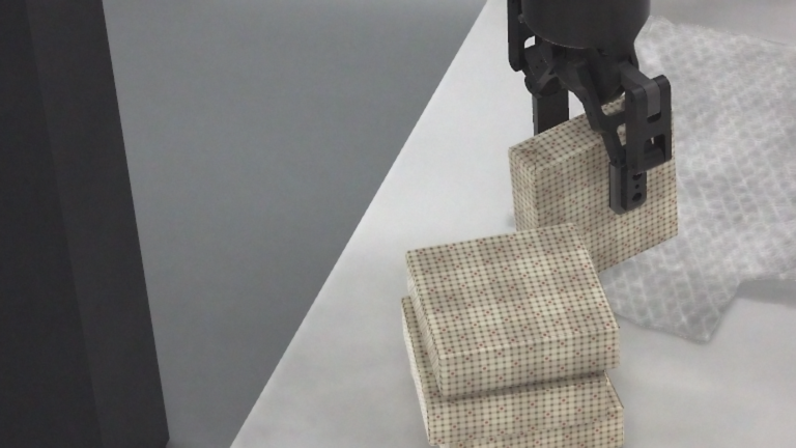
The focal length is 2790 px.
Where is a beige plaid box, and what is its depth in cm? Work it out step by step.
Location: (544, 327)
Opposite edges: (419, 325), (605, 292)
Apparent size = √((605 − 419)² + (325 − 292)²) = 189 px
Physical size ≈ 10.7 cm
Distance from the camera = focal length × physical size ÷ apparent size = 2790 × 10.7 ÷ 189 = 158.0 cm
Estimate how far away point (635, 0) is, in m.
1.60
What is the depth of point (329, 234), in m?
3.05
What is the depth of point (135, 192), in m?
3.13
